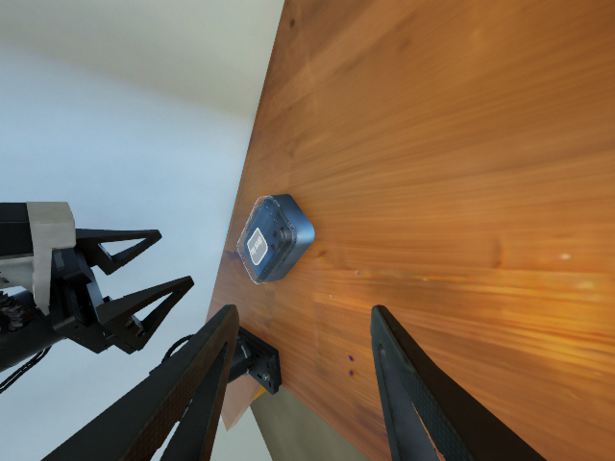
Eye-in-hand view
What's the horizontal offset of the dark blue soap box at (262, 236) from the tool tip in this view (inches)?
left 2.4 inches

What's the horizontal offset of the point at (117, 310) from the tool tip in this view (inches)?
left 6.4 inches

What's the horizontal offset of the point at (172, 285) from the tool tip in this view (inches)?
left 5.6 inches

What's the horizontal offset of the point at (3, 303) from the tool tip in this view (inches)?
left 8.4 inches

How far must I push the gripper forward so the fingertips line up with the dark blue soap box at (262, 236) (inches)?
6.5 inches

